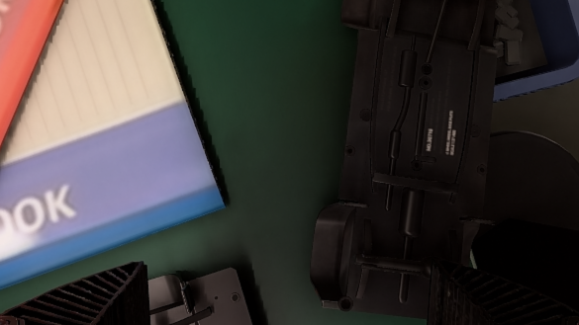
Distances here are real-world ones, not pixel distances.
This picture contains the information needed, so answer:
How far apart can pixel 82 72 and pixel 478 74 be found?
0.192 m

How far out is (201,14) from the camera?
251mm

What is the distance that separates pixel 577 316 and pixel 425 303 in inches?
4.19

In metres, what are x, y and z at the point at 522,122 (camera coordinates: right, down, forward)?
(0.468, -0.080, 0.998)

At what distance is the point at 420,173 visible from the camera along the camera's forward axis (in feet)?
0.746

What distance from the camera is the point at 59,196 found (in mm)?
237

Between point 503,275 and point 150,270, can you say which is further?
point 503,275

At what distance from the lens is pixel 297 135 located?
25.0 centimetres

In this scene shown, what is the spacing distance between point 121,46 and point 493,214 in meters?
0.624

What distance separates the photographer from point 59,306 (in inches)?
5.09

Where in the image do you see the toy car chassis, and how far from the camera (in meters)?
[438, 165], 0.229 meters

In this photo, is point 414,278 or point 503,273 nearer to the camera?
point 414,278

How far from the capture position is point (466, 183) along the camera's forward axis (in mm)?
230

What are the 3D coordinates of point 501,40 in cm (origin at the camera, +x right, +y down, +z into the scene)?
(30.1, -17.3, 70.1)

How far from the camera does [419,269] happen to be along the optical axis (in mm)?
214

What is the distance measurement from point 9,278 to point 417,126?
20.9 cm

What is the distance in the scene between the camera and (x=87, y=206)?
9.37 inches

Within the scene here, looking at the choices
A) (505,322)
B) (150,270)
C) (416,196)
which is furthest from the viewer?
(150,270)
